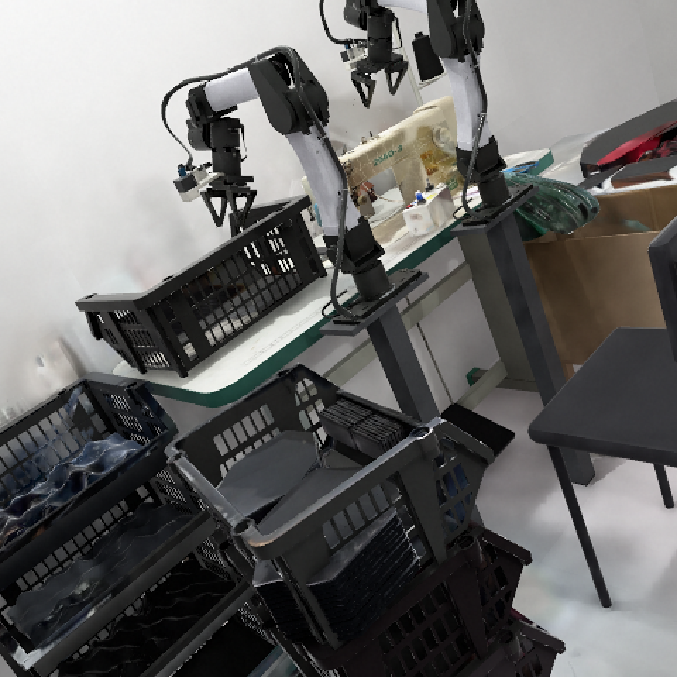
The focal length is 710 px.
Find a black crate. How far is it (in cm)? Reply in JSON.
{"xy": [157, 325], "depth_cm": 135.7}
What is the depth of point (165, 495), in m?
1.649
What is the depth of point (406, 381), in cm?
138.0
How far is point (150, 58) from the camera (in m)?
1.706
